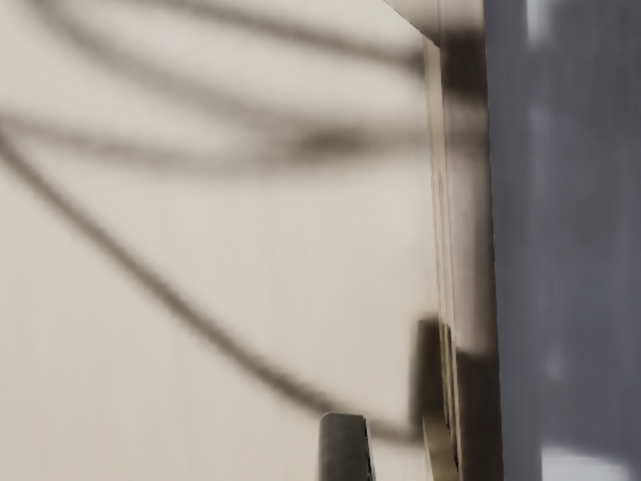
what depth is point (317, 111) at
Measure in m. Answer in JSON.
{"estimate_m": 0.253}

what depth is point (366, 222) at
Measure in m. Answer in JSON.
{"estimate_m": 0.259}

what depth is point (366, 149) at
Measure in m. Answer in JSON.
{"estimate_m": 0.255}

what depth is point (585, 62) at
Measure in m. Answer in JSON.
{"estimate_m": 0.254}

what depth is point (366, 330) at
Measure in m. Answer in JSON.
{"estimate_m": 0.266}

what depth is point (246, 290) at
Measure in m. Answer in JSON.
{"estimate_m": 0.264}

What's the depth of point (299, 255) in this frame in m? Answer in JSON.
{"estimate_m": 0.262}

